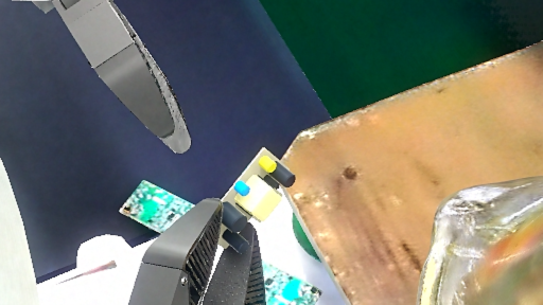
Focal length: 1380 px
What distance is the surface at <468, 174> from the camera at?
[a] 38 in [b] 61 in [c] 96 in [d] 152 in
a
the camera and the circuit board at <255, 202> more than 40 in apart?
[a] Yes [b] No
b
Which one's further back, the surface at <490, 223> or the surface at <368, 304>?
[a] the surface at <490, 223> [b] the surface at <368, 304>
b
Estimate the distance that separates the circuit board at <255, 202> and the surface at <316, 111>.
[a] 29 in [b] 14 in
b
Let me know how far beyond the surface at <100, 17> the surface at <206, 84> sits along the viewing direction.
[a] 14 in [b] 7 in
a
Please report the distance between the lens and the surface at <309, 32>.
[a] 64 in [b] 46 in
b
